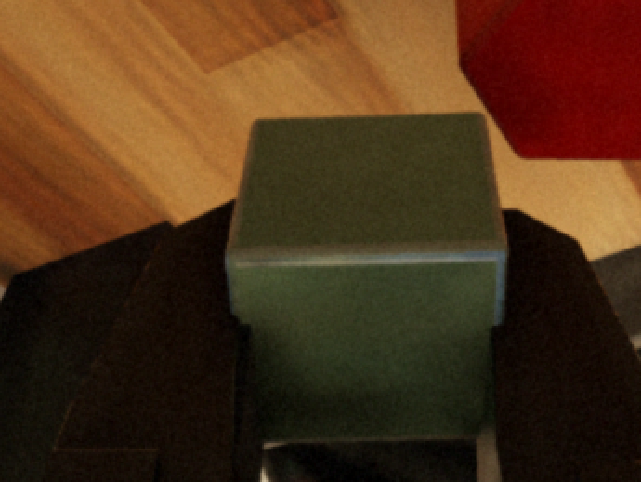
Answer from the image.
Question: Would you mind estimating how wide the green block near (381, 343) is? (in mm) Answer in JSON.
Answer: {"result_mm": 29}

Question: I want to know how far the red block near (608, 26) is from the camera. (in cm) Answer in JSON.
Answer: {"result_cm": 14.5}

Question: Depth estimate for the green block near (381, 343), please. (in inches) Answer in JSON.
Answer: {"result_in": 4.6}

